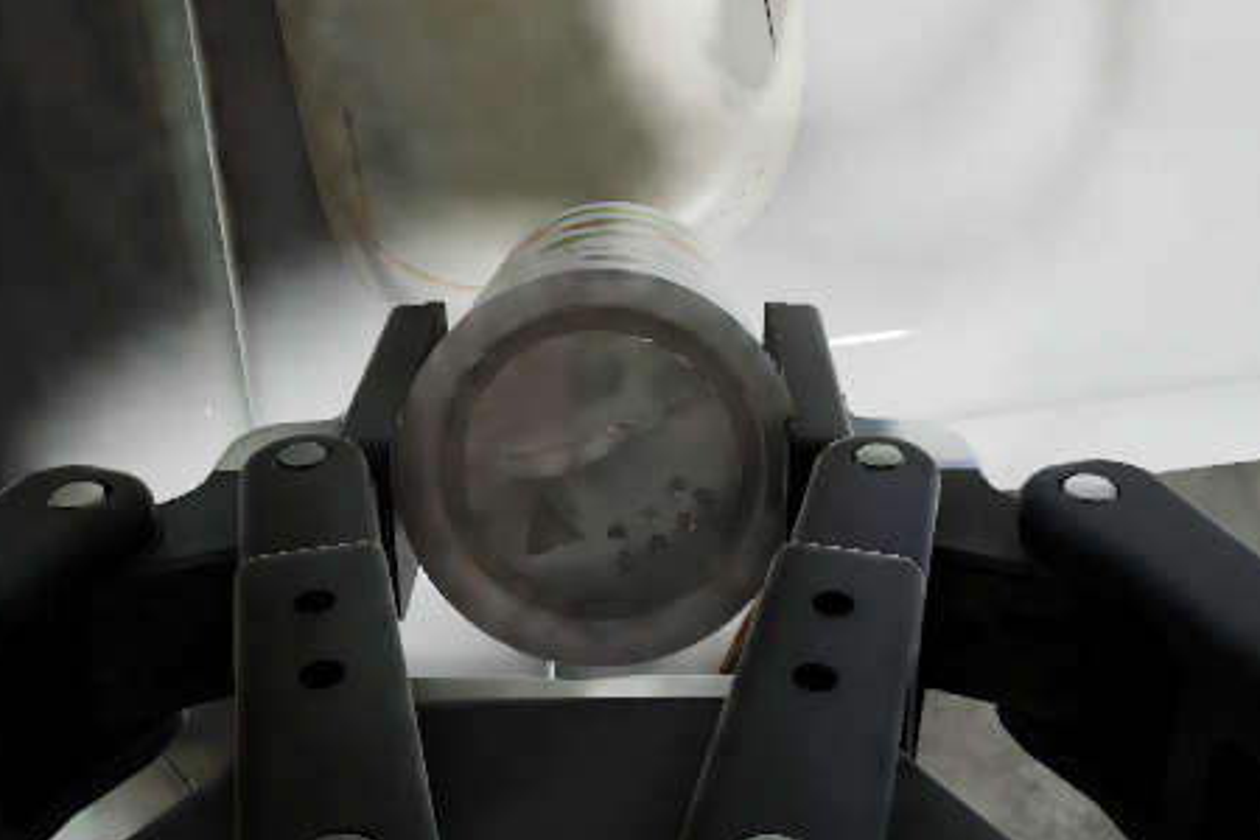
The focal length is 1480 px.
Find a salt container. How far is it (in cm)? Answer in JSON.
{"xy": [553, 480], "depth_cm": 15.3}
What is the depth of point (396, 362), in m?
0.162
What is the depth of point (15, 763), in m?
0.133
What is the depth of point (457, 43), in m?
0.357
